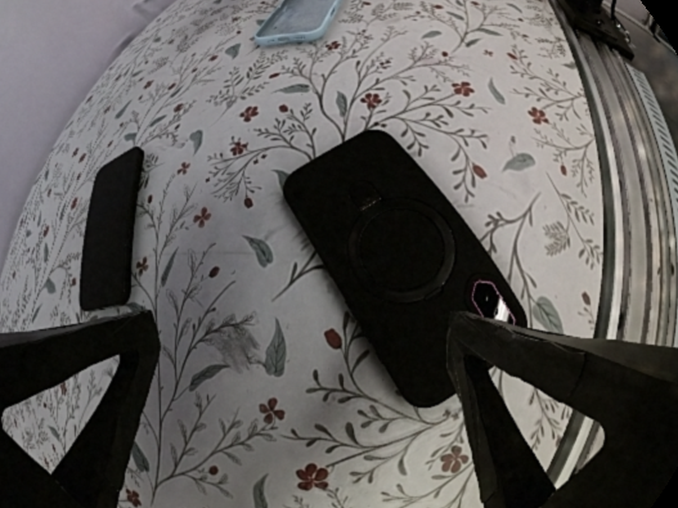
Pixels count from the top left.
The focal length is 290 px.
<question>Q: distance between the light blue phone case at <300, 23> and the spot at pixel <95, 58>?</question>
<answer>Around 456 mm</answer>
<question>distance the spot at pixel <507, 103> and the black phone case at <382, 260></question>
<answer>Around 164 mm</answer>
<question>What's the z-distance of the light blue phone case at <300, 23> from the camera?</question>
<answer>Around 232 mm</answer>
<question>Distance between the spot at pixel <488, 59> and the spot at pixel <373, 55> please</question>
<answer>Around 103 mm</answer>
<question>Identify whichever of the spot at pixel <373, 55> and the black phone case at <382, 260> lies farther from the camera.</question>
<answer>The spot at pixel <373, 55></answer>
